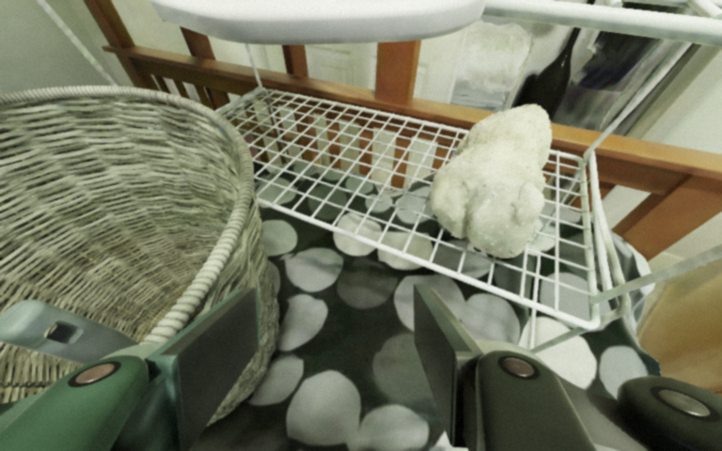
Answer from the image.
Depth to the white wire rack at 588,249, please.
approx. 9.7 in
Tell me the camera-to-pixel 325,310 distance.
approx. 14.1 in
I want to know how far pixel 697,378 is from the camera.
approx. 30.5 in
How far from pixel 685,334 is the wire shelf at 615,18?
approx. 53.5 in
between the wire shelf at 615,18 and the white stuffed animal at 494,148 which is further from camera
the white stuffed animal
